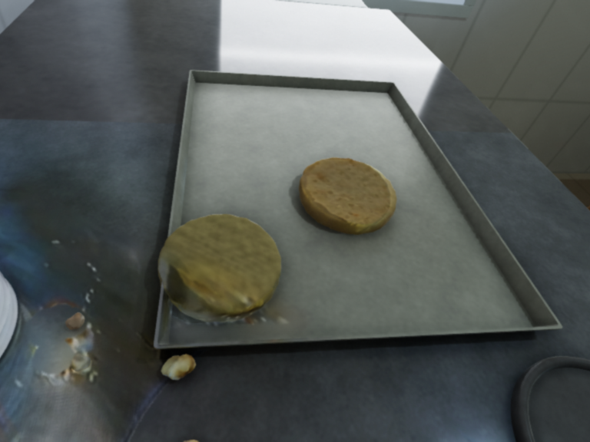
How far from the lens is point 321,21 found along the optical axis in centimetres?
62.5

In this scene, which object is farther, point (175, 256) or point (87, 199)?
point (87, 199)

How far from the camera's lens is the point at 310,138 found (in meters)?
0.365

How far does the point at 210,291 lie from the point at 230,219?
6.1 centimetres

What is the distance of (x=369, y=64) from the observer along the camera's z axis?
0.524 metres

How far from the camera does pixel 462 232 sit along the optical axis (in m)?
0.302

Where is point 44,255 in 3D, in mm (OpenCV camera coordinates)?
(-169, 23, 229)

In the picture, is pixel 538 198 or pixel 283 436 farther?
pixel 538 198

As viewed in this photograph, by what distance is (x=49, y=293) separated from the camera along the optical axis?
21.1cm

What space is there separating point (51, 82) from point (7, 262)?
24.7 centimetres

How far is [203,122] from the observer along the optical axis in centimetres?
35.7

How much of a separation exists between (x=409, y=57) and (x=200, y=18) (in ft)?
1.101

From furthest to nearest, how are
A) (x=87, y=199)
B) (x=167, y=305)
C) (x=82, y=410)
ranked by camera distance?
(x=87, y=199)
(x=167, y=305)
(x=82, y=410)

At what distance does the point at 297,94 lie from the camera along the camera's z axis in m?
0.425

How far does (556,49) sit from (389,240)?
1704 millimetres

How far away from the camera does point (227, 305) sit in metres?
0.208

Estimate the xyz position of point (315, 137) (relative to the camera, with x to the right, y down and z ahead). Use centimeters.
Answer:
(2.0, -8.5, 36.7)
